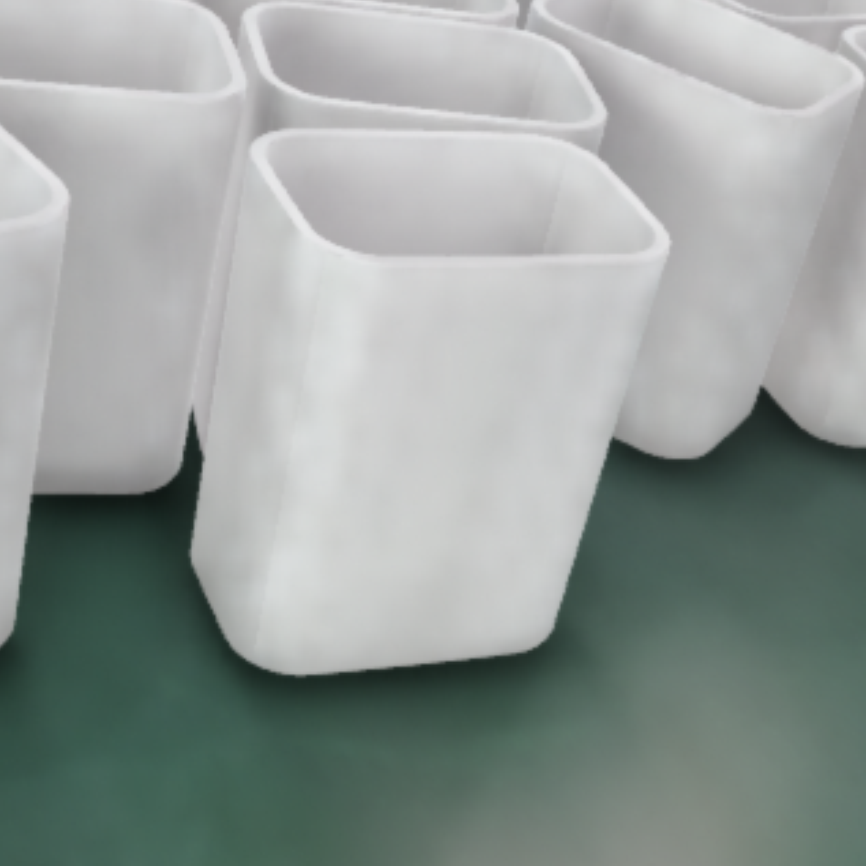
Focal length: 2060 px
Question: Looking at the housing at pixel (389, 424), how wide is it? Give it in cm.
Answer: 4.4 centimetres

